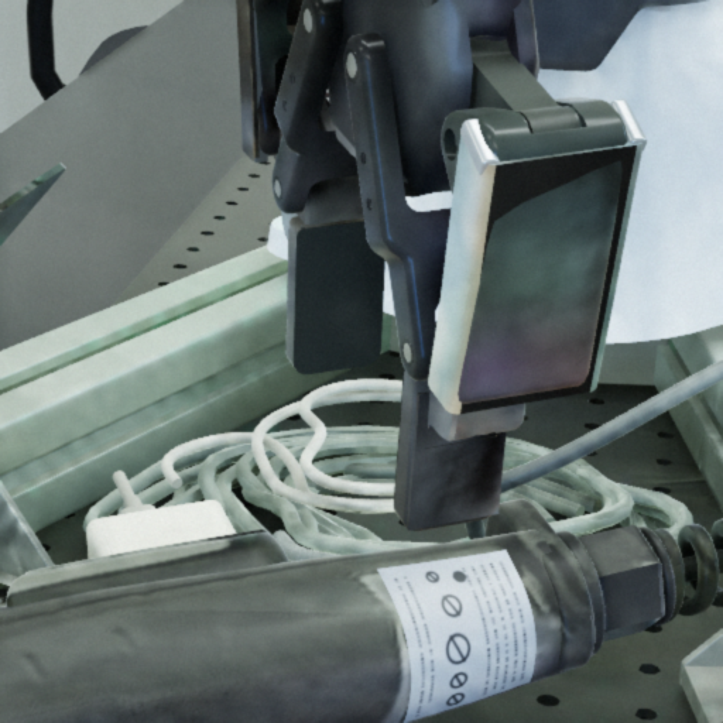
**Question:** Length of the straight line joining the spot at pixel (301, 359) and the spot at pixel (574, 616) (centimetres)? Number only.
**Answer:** 9

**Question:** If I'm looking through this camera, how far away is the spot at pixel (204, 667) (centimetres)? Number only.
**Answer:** 48

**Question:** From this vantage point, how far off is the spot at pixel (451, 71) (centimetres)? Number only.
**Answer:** 40

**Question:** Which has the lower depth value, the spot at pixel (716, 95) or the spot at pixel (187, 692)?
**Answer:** spot at pixel (187, 692)

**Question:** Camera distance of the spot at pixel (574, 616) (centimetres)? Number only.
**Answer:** 51

